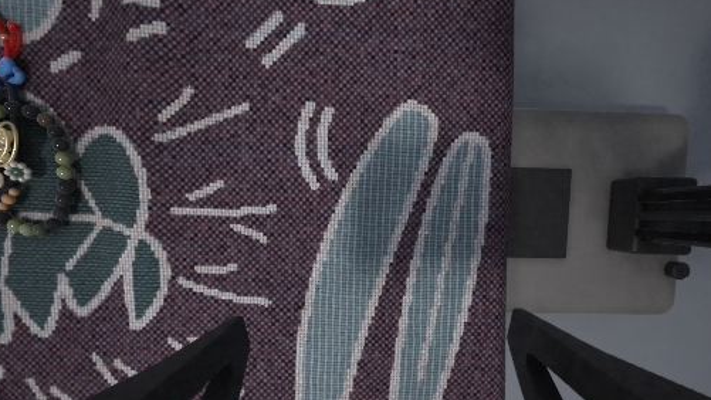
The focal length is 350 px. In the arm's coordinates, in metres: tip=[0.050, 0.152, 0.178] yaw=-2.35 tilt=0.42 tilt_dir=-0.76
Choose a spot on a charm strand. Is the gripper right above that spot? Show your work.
Charm strand: pixel (0, 151)
Spot straight below the gripper: (378, 275)
Error right in the picture ≈ -0.202 m
Error up in the picture ≈ 0.076 m
Picture right, in the arm's axes = (cos(yaw), sin(yaw)) = (cos(-2.35), sin(-2.35)) = (-0.703, -0.711)
Picture up, in the arm's axes = (-sin(yaw), cos(yaw)) = (0.711, -0.703)
Move = error right × picture right + error up × picture up = -0.202 × (-0.703, -0.711) + 0.076 × (0.711, -0.703) = (0.196, 0.090) m
Target = tip + move = (0.050, 0.152) + (0.196, 0.090) = (0.246, 0.242) m
Distance to move = √(0.196² + 0.090²) = 0.216 m
Lined up (within 0.02 m)? 0.216 ≥ 0.02, so no
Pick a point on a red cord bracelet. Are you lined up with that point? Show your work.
Red cord bracelet: pixel (6, 39)
Spot straight below the gripper: (378, 275)
Error right in the picture ≈ -0.204 m
Error up in the picture ≈ 0.138 m
Picture right, in the arm's axes = (cos(yaw), sin(yaw)) = (cos(-2.35), sin(-2.35)) = (-0.703, -0.711)
Picture up, in the arm's axes = (-sin(yaw), cos(yaw)) = (0.711, -0.703)
Move = error right × picture right + error up × picture up = -0.204 × (-0.703, -0.711) + 0.138 × (0.711, -0.703) = (0.242, 0.048) m
Target = tip + move = (0.050, 0.152) + (0.242, 0.048) = (0.292, 0.200) m
Distance to move = √(0.242² + 0.048²) = 0.247 m
Lined up (within 0.02 m)? 0.247 ≥ 0.02, so no
